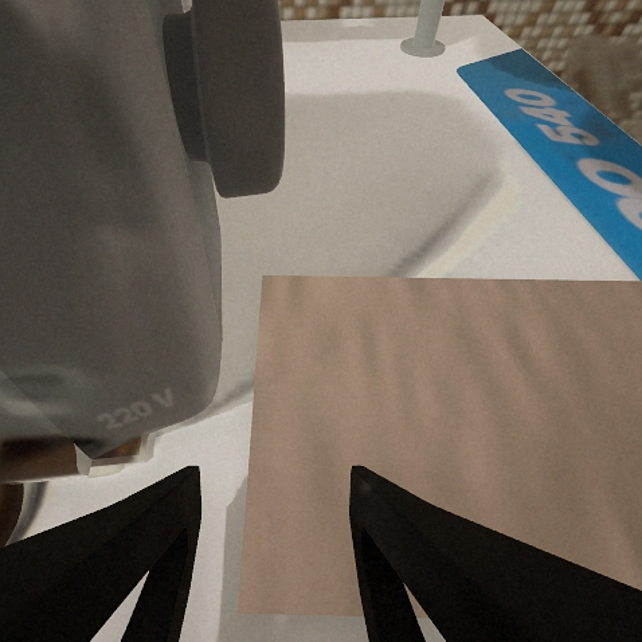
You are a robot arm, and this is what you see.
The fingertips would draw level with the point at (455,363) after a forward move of 4 centimeters.
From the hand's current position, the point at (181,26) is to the left.
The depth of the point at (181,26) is 10 centimeters.
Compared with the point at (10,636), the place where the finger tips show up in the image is higher.
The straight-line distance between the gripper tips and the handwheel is 10 centimeters.
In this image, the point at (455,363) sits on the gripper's right.
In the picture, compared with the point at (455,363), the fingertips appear lower.
